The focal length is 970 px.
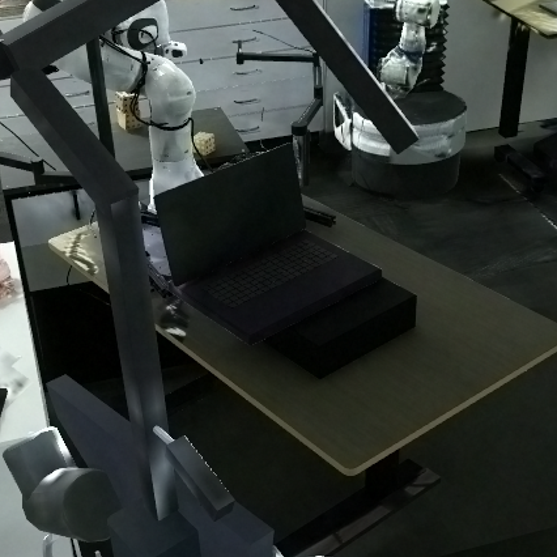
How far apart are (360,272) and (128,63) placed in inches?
30.92

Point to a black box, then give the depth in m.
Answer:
(354, 336), 2.085 m

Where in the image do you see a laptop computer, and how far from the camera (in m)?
(263, 250), 2.316 m

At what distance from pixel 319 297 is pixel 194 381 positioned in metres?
1.126

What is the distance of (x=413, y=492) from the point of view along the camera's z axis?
8.768 feet

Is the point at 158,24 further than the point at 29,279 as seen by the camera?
No

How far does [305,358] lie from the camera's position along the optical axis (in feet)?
6.816

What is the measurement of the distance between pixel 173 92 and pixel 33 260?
34.17 inches

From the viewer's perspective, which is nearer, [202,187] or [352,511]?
[202,187]

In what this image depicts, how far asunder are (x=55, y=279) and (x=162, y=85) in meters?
0.894

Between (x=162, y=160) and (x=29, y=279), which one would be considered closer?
(x=162, y=160)

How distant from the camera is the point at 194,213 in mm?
2172

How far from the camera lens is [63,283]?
306.7cm

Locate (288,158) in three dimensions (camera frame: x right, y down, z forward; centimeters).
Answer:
(2.3, -28.3, 231.4)

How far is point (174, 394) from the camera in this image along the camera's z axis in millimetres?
3100

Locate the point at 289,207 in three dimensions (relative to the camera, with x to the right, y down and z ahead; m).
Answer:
(0.027, -0.171, 2.348)

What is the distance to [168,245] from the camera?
214.4 centimetres

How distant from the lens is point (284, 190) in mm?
2326

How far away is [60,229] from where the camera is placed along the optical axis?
2.971 meters
